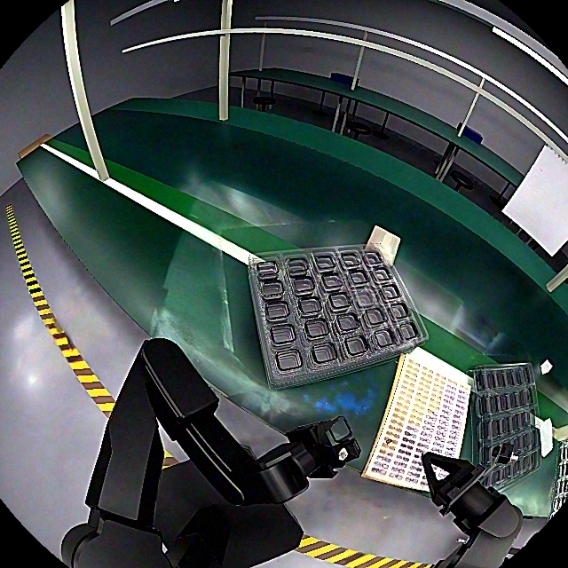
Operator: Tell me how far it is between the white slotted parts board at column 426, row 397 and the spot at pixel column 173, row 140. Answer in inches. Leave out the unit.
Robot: 61.4
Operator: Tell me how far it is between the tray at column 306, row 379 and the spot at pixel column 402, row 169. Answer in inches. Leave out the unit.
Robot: 49.6
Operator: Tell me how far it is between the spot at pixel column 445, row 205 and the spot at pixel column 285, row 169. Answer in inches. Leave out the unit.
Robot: 32.3
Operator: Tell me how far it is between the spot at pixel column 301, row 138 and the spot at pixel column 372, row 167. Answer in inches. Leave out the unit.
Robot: 16.7
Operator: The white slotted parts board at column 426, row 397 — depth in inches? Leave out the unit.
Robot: 19.3
